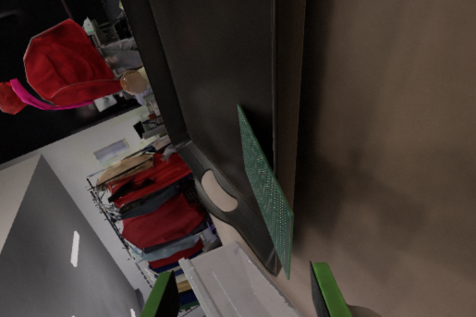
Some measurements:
[request] As viewed from the wrist camera, by how much is the green circuit board at pixel (x=278, y=231) above or below the gripper's line? Measure in cm.
[reply] Up by 0.3 cm.
[request] gripper has to go left to reach the green circuit board at pixel (x=278, y=231)?
[reply] No.
[request] The point at (x=373, y=309): left or right of the hand?
[reply] Right.
[request] Give the horizontal offset in the image from the fingertips to the point at (x=203, y=184). Measure in cm.
[reply] Left by 7.6 cm.
[request] In the wrist image, what vertical offset does the point at (x=373, y=309) have from the end effector's pointing axis? Measure in cm.
[reply] Down by 5.5 cm.
[request] How far ahead along the tool axis is the green circuit board at pixel (x=278, y=231) from the TCP? Measure in cm.
[reply] 4.4 cm.
